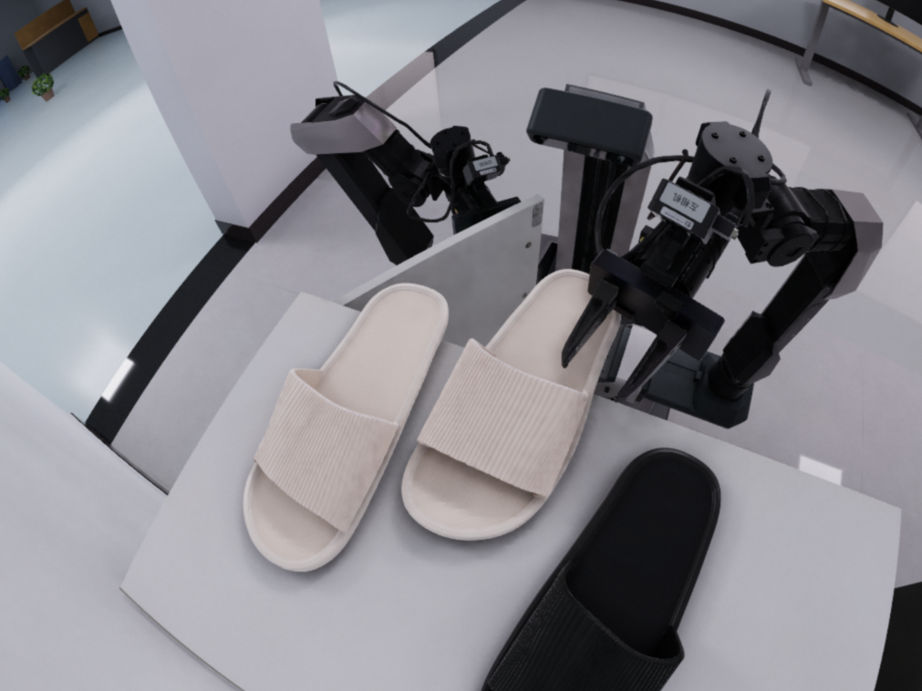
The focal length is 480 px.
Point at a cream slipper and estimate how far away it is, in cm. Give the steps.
Position in the image: (473, 488)
Endpoints: (452, 372), (579, 439)
Size in the image = sqrt((579 - 452)**2 + (439 - 372)**2) = 144 px
True size ~ 10.3 cm
Distance = focal length * true size / size in the image = 480 * 10.3 / 144 = 34.3 cm
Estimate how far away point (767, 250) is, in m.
0.351
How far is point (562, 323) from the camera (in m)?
0.389
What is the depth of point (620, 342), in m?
0.938
